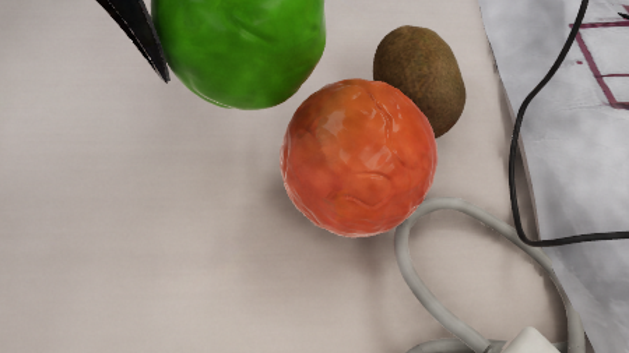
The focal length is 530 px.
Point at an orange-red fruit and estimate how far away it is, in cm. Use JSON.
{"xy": [372, 144], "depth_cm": 22.6}
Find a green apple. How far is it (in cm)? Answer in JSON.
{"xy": [222, 18], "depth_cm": 21.4}
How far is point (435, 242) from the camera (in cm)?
27.6
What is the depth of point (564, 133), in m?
0.306
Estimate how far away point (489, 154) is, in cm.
31.9
